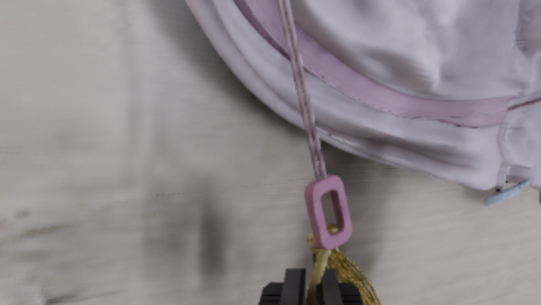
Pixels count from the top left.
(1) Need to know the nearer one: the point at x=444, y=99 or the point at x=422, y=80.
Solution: point at x=422, y=80
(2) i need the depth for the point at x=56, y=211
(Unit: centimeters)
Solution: 17.3
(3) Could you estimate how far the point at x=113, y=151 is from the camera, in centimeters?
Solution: 17.8
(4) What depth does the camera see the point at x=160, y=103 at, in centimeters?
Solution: 18.3
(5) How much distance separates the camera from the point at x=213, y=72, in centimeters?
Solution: 19.0
